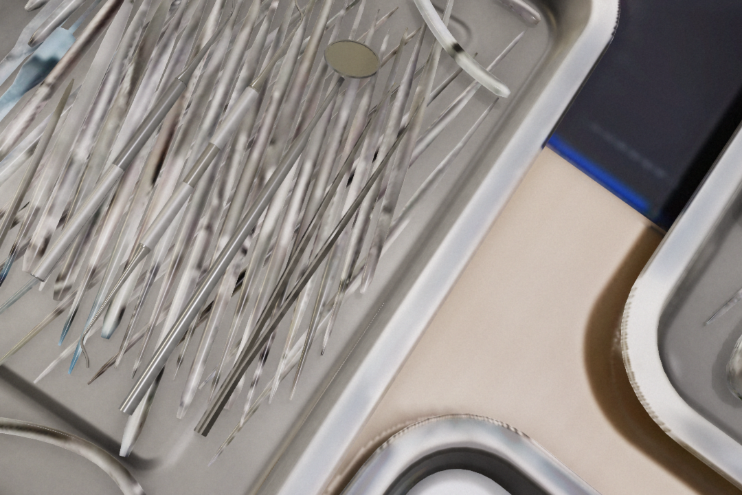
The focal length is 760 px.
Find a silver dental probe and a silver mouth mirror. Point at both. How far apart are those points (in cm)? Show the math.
Silver dental probe: pixel (256, 87), depth ≈ 29.1 cm
Silver mouth mirror: pixel (162, 353), depth ≈ 25.7 cm
Gap across the image ≈ 10.0 cm
Depth gap = 29.1 - 25.7 = 3.4 cm
Distance = √(gap across the image² + depth gap²) = √(10.0² + 3.4²) = 10.6 cm
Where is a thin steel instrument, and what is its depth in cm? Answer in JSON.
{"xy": [299, 75], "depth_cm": 30.0}
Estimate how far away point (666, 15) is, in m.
0.344
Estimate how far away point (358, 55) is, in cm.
30.0
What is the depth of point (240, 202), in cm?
28.2
